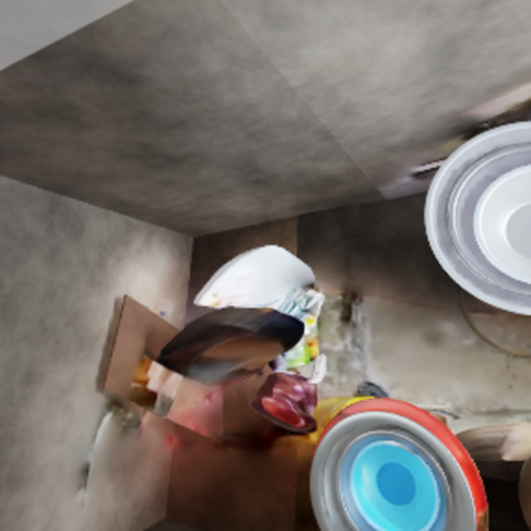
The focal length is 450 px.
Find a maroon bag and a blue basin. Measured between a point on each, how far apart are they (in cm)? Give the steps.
Maroon bag: at (281, 395), depth: about 211.0 cm
Blue basin: at (386, 483), depth: about 154.0 cm
Gap in the image plane: about 33.4 cm
Depth gap = 211.0 - 154.0 = 57.0 cm
Total distance = sqrt(gap in the image plane^2 + depth gap^2) = sqrt(33.4^2 + 57.0^2) = 66.1 cm
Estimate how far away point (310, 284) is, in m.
2.273
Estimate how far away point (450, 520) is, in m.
1.351
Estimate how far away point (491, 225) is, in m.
1.492
